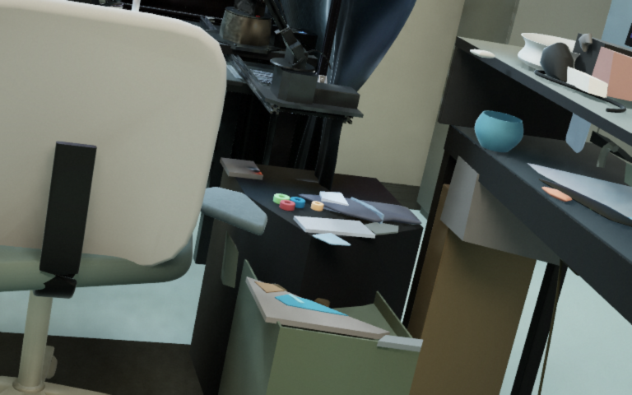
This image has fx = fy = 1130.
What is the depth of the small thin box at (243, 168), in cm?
274.9
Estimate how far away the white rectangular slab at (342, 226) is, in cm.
258.5
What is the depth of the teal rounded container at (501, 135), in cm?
246.8
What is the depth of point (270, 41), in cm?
302.5
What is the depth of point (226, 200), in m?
2.362
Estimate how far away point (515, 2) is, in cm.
396.5
